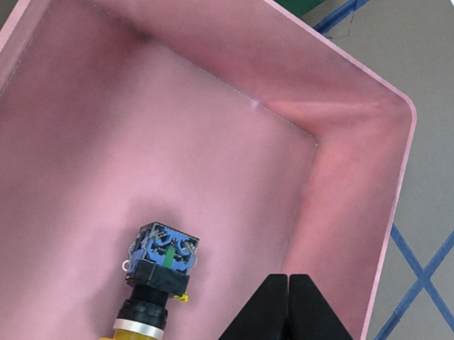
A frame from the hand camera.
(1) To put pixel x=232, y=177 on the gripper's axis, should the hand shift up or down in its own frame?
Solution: down
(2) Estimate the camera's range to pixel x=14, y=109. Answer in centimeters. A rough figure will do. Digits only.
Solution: 33
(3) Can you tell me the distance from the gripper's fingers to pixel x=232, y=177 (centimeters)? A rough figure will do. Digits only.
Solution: 29
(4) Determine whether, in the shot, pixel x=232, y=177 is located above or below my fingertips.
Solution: above
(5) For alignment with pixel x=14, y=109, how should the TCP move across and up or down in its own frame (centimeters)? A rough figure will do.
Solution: left: 17, down: 3
